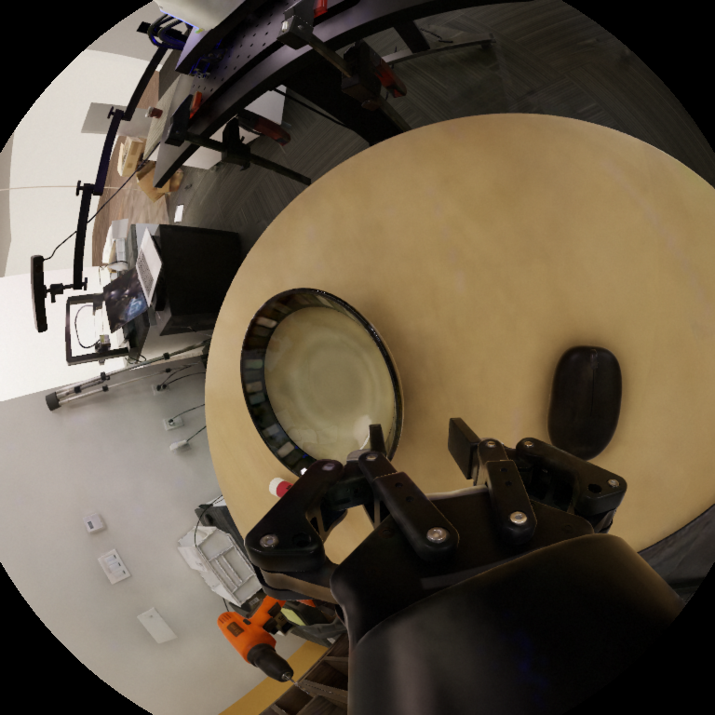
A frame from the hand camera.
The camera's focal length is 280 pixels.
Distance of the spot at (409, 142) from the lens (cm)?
approx. 21.6 cm
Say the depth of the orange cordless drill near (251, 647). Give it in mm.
approx. 243 mm
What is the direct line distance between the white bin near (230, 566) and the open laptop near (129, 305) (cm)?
approx. 126.7 cm
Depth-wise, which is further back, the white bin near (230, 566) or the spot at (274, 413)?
the white bin near (230, 566)
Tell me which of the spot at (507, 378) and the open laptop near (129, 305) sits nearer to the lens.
the spot at (507, 378)
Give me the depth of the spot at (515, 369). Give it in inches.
approx. 8.2 in
